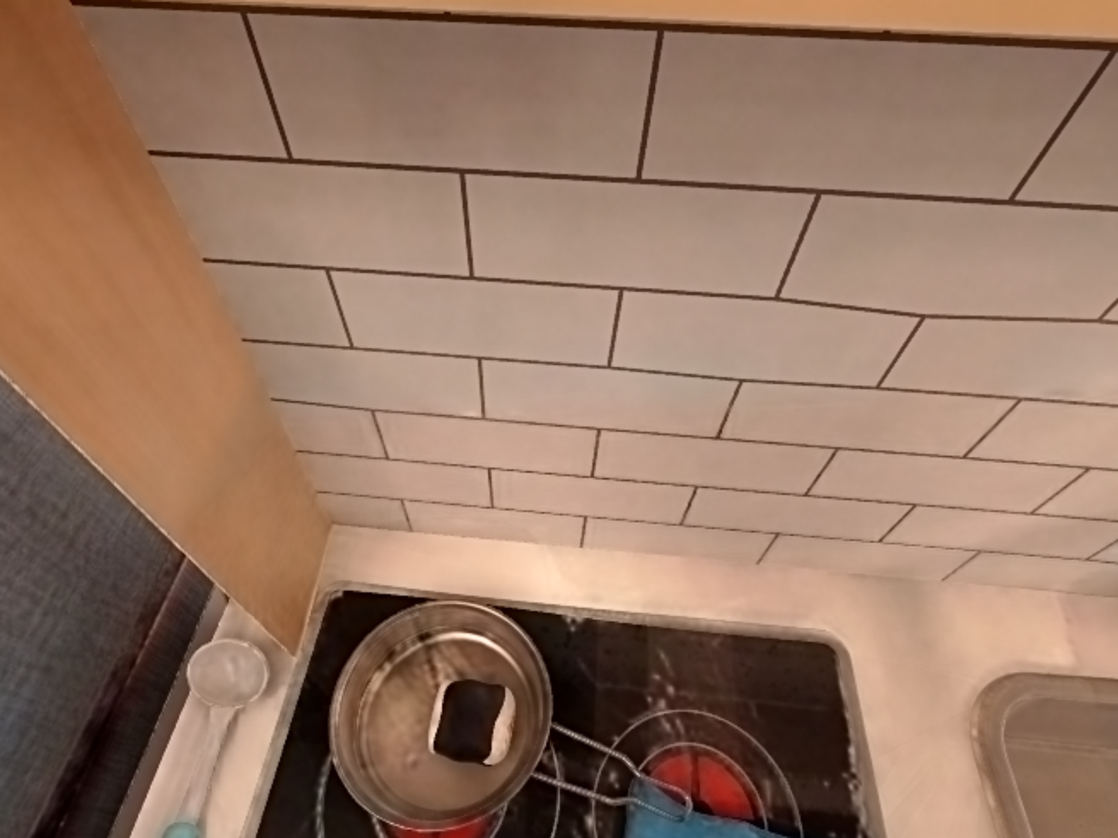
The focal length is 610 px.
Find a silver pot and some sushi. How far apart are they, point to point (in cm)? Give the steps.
Silver pot: at (407, 797), depth ≈ 27.3 cm
Sushi: at (470, 722), depth ≈ 26.4 cm
Offset across the image ≈ 4.7 cm
Depth offset = 27.3 - 26.4 = 0.9 cm
Total distance = √(offset across the image² + depth offset²) = √(4.7² + 0.9²) = 4.8 cm
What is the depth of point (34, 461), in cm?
29.7
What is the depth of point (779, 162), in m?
0.163
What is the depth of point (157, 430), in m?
0.194
